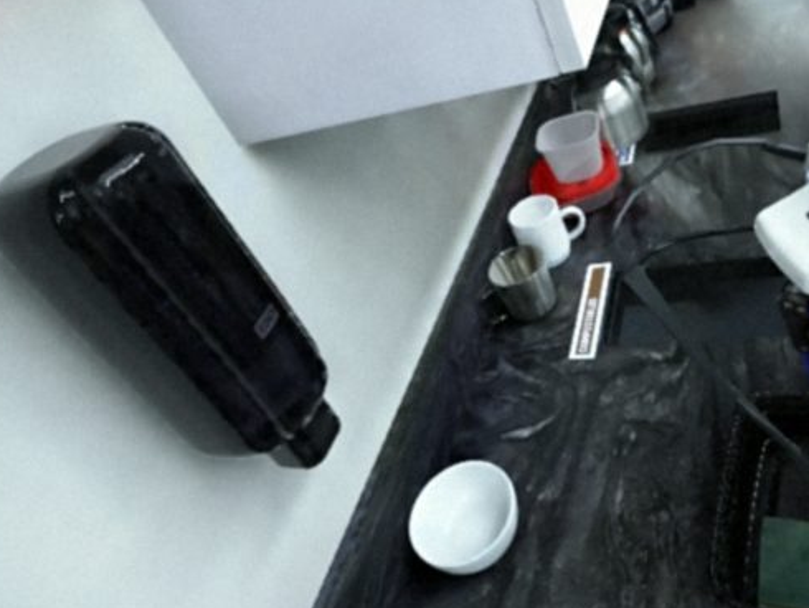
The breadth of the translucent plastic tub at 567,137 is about 89mm.
